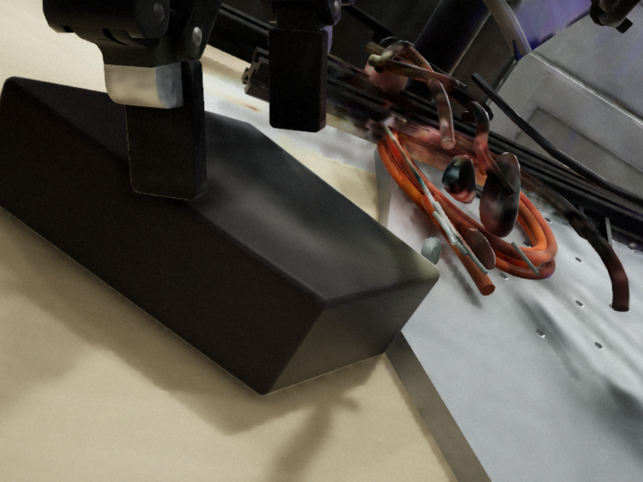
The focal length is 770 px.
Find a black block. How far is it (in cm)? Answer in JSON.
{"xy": [306, 300], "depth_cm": 22.9}
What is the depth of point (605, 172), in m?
1.13
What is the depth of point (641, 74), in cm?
106.1
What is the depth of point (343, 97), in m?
0.42
